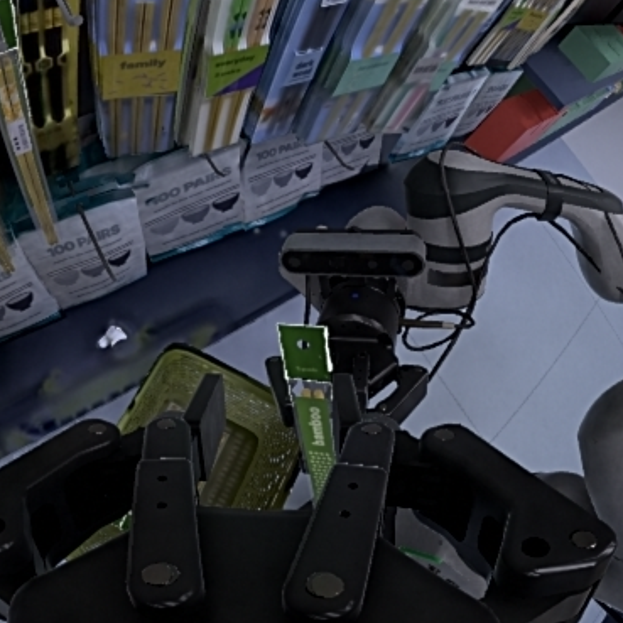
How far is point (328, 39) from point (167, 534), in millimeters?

457

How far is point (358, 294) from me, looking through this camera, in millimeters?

401

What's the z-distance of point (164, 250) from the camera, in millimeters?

799

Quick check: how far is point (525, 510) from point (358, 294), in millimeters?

327

